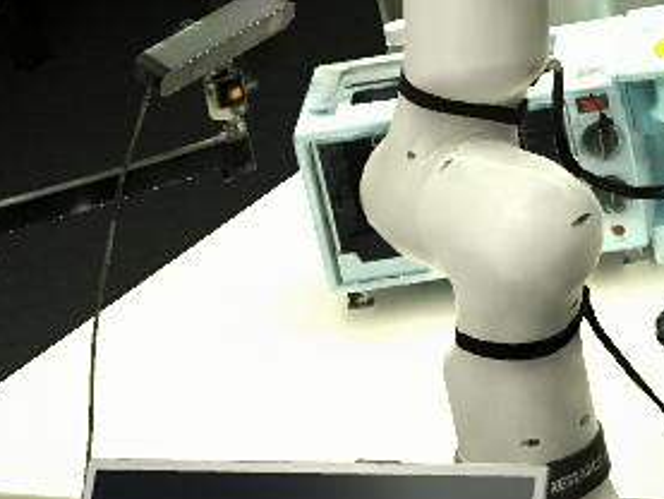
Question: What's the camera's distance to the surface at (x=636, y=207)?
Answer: roughly 15 feet

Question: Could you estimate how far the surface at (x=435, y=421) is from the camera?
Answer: roughly 14 feet

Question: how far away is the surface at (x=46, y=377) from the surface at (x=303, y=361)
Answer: roughly 1 foot

